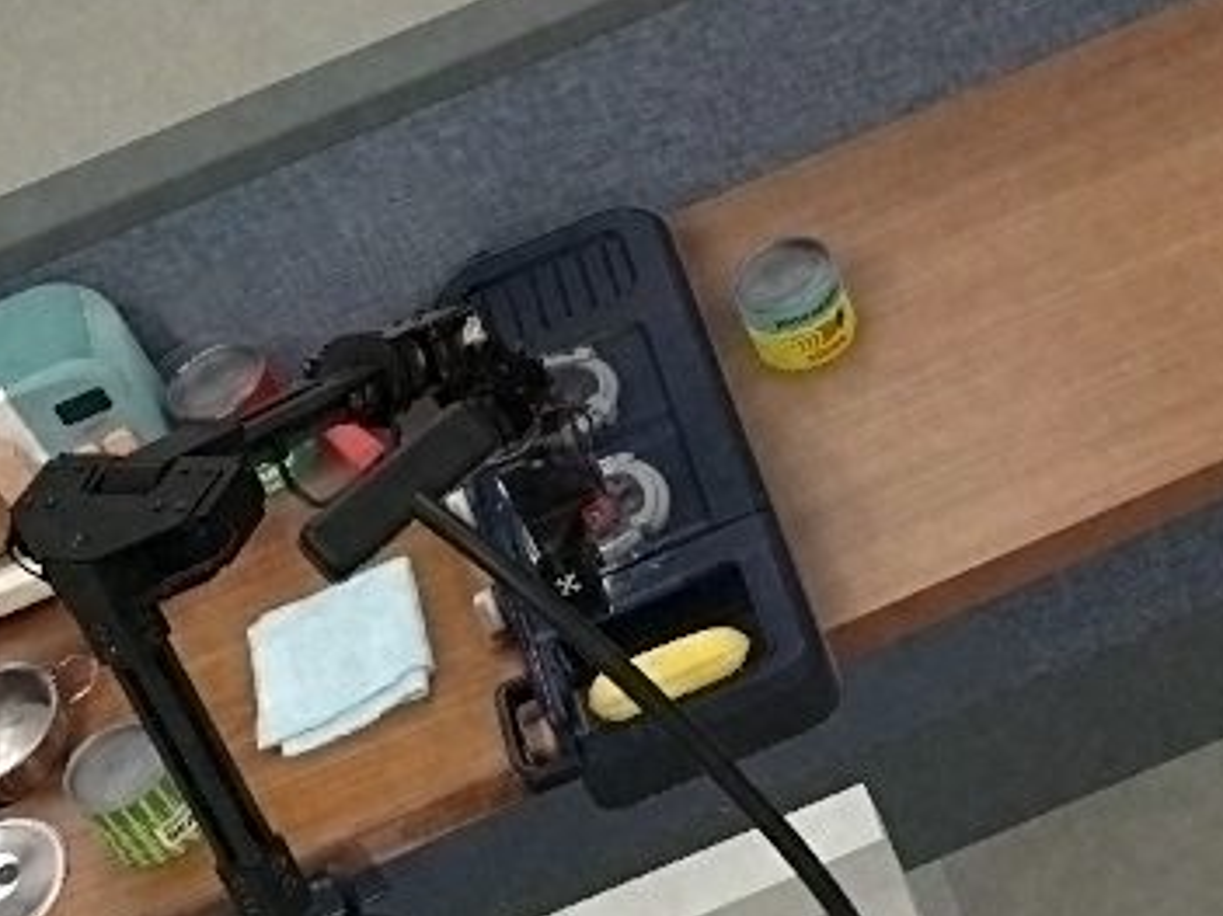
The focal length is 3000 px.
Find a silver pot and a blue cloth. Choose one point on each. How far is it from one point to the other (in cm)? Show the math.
Silver pot: pixel (5, 743), depth ≈ 176.5 cm
Blue cloth: pixel (388, 663), depth ≈ 172.0 cm
Gap in the image plane ≈ 24.1 cm
Depth gap = 176.5 - 172.0 = 4.5 cm
Straight-line distance = √(gap in the image plane² + depth gap²) = √(24.1² + 4.5²) = 24.5 cm
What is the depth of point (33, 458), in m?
1.768
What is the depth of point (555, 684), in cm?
162.5
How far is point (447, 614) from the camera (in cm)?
174.6
